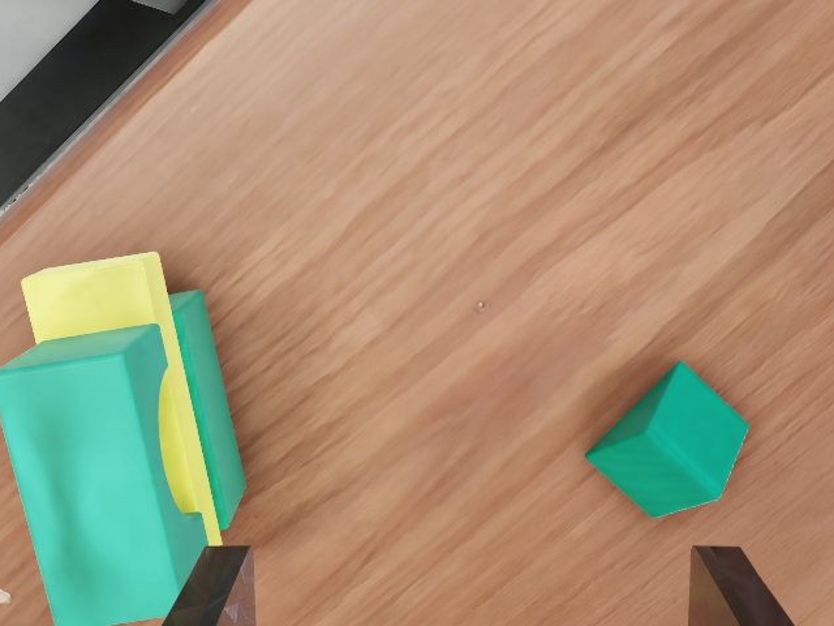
[INFO] end effector lateral offset to the green rectangular block located at [224, 476]: left 2.5 in
[INFO] the green arch block located at [115, 553] ahead of fingertips along the approach axis: 1.9 in
[INFO] in-plane offset from the tool axis to the point at [688, 317]: right 2.6 in, up 0.7 in
[INFO] fingertip distance (the green block located at [656, 461]): 4.8 in
[INFO] the green arch block located at [115, 553] L/R of the gripper: left
[INFO] the point at [508, 58] alignment move from the tool axis: right 0.5 in, up 3.6 in
[INFO] the point at [347, 575] L-R distance from jaws: left 1.3 in
[INFO] the green rectangular block located at [224, 476] forward distance from tips along the tool axis: 4.0 in
